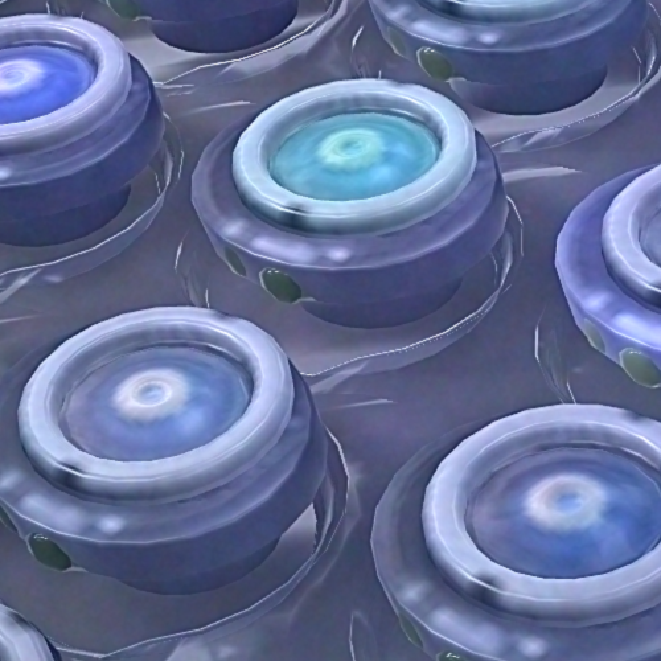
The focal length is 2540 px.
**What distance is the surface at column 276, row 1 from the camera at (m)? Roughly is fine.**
0.35 meters.

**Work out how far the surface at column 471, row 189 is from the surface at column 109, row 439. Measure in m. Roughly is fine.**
0.06 meters.

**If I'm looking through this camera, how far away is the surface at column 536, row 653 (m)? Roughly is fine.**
0.24 meters.

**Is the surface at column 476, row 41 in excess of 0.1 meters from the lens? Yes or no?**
Yes.

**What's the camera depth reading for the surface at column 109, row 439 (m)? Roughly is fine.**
0.27 meters.

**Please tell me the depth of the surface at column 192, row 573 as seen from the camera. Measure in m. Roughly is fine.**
0.27 meters.

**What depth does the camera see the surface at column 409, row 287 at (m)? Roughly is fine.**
0.30 meters.

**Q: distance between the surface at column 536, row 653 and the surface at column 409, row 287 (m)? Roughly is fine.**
0.07 meters.

